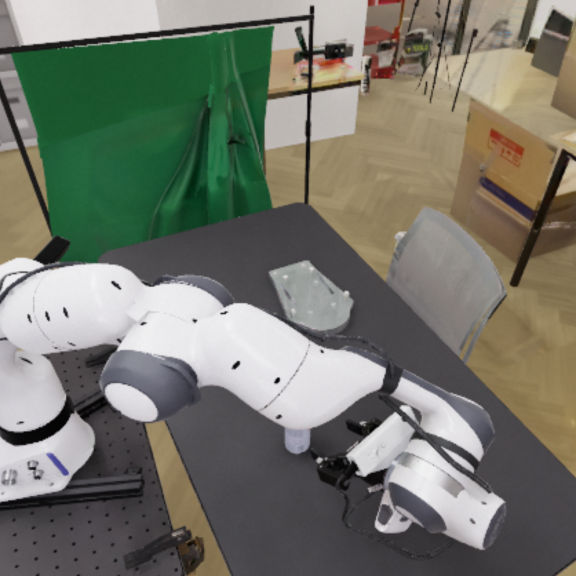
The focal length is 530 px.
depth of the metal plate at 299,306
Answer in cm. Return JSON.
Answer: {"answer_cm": 140}
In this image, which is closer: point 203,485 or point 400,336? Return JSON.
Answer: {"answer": "point 203,485"}
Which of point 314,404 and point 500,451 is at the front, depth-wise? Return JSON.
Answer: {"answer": "point 314,404"}
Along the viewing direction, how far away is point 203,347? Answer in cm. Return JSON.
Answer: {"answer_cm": 64}
